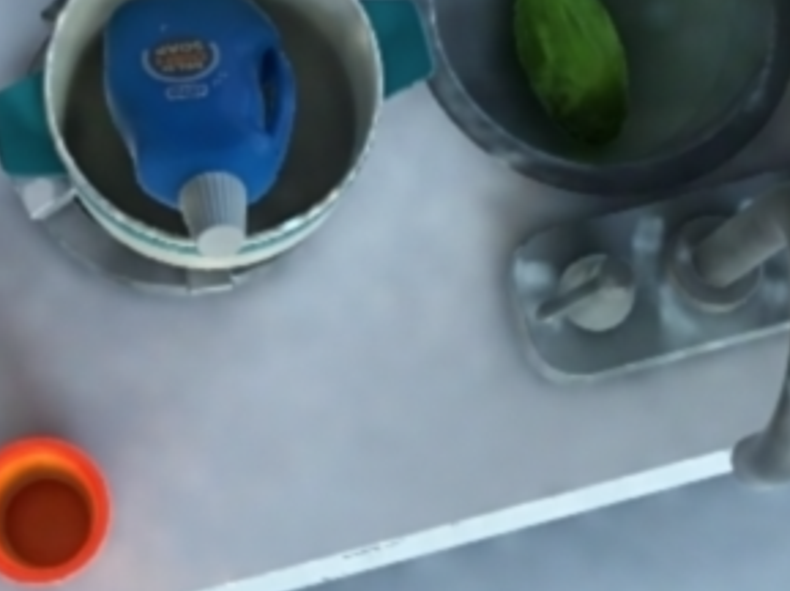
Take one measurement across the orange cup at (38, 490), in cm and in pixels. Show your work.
Actual size ~ 5.1 cm
Opposite edges: (38, 438), (38, 585)
Size in the image = 585 - 438 = 147 px
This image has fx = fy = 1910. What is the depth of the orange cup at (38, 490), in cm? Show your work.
Distance from the camera = focal length * actual size / size in the image = 1910 * 5.1 / 147 = 66.3 cm
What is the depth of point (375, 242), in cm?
76.7
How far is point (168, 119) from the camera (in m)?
0.682
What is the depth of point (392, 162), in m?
0.777
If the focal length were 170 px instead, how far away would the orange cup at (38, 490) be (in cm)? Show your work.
Distance from the camera = focal length * actual size / size in the image = 170 * 5.1 / 147 = 5.9 cm
